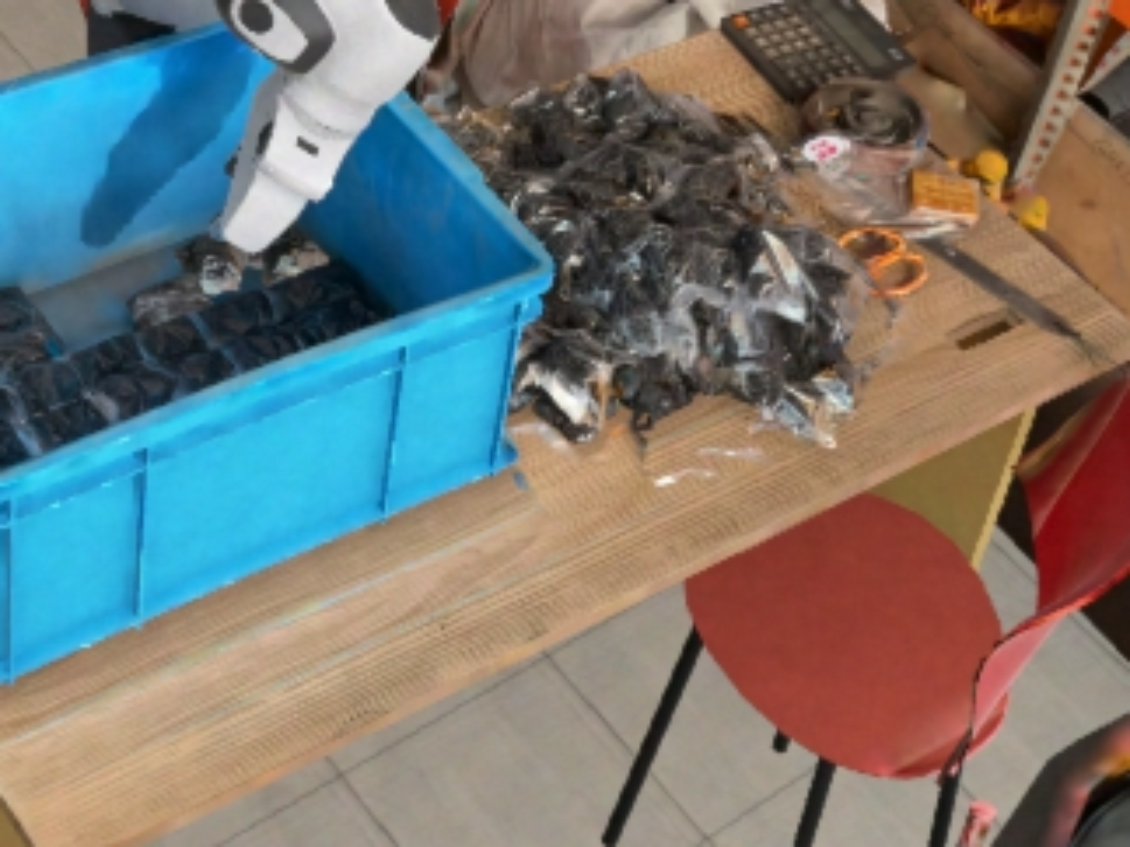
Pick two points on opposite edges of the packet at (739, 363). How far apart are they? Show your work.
Physical size: about 8.2 cm
Edges: (699, 354), (783, 373)
Apparent size = sqrt((783 - 699)^2 + (373 - 354)^2) = 86 px
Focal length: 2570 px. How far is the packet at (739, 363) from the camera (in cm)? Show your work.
Depth = focal length * physical size / apparent size = 2570 * 8.2 / 86 = 245.0 cm
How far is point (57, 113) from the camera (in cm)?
226.9
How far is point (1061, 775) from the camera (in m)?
2.763
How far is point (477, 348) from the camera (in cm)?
217.9
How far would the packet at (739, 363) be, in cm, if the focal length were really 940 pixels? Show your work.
Depth = focal length * physical size / apparent size = 940 * 8.2 / 86 = 89.6 cm
